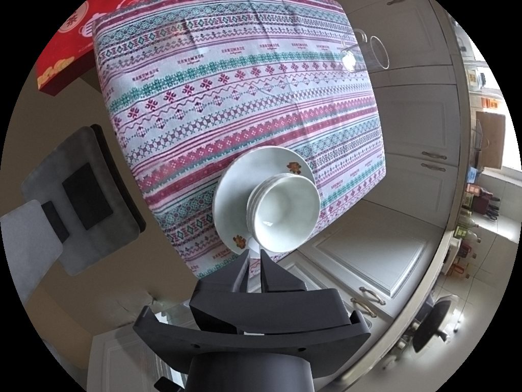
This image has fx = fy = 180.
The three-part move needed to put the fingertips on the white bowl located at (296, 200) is 6 centimeters to the right, 1 centimeter up and 13 centimeters forward.
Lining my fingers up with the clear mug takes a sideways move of 22 centimeters to the right.
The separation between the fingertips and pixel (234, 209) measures 13 centimeters.
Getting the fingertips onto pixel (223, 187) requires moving 4 centimeters to the left, 3 centimeters up and 10 centimeters forward.
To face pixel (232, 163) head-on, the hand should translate 3 centimeters to the left and 7 centimeters up.
